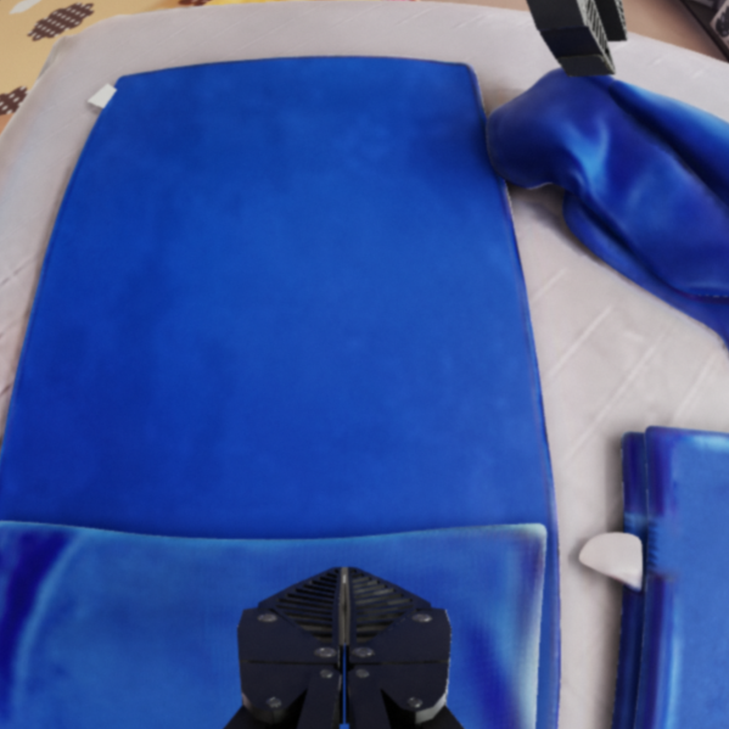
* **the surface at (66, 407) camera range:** 26.3 cm
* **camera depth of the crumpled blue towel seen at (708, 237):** 29.1 cm
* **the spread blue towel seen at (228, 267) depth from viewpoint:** 30.1 cm
